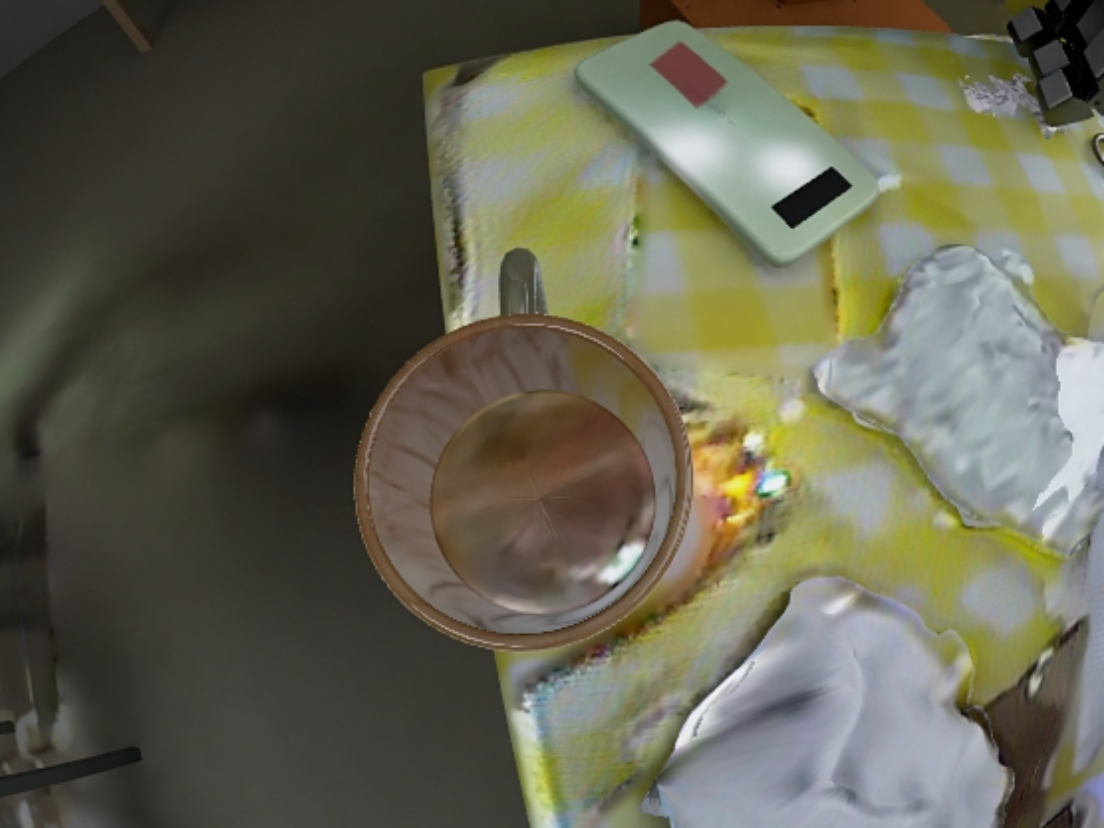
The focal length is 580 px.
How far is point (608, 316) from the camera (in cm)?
23.6
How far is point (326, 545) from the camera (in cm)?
95.8
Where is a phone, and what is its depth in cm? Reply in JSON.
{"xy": [767, 185], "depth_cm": 23.6}
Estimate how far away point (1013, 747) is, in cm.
16.2
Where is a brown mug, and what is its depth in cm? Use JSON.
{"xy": [570, 471], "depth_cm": 17.0}
